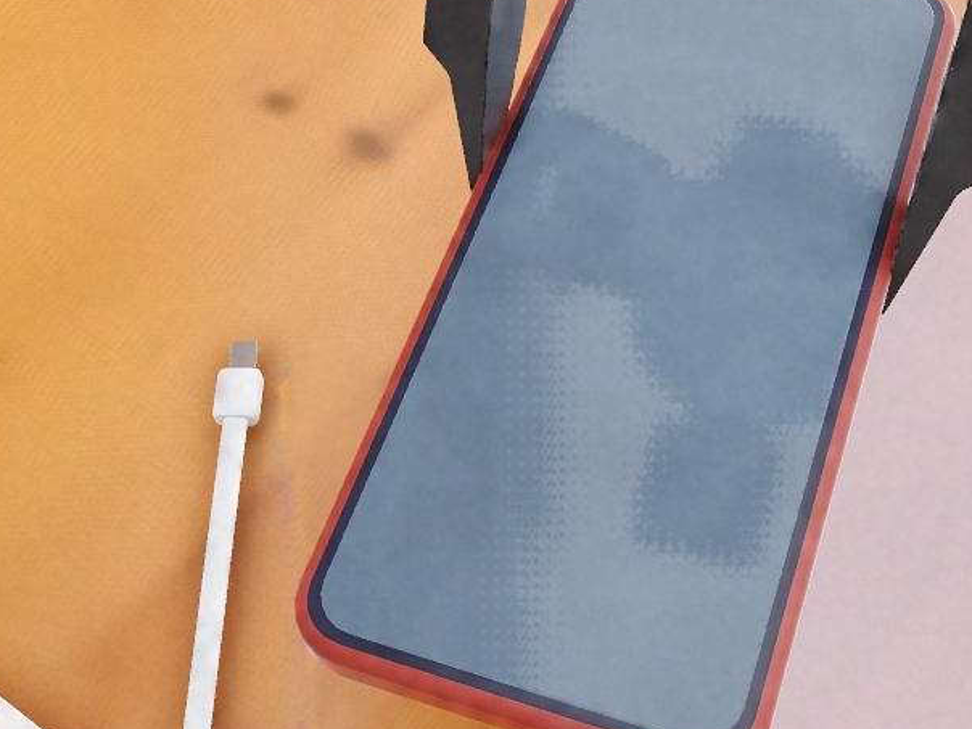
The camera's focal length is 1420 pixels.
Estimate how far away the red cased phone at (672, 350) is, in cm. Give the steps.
Physical size ≈ 7.7 cm
Edges: (430, 286), (857, 400)
Size in the image = √((857 − 430)² + (400 − 286)²) = 442 px
Depth = focal length × physical size / size in the image = 1420 × 7.7 / 442 = 24.7 cm
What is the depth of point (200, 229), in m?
0.364
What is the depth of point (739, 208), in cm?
25.8
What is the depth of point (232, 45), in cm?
39.3
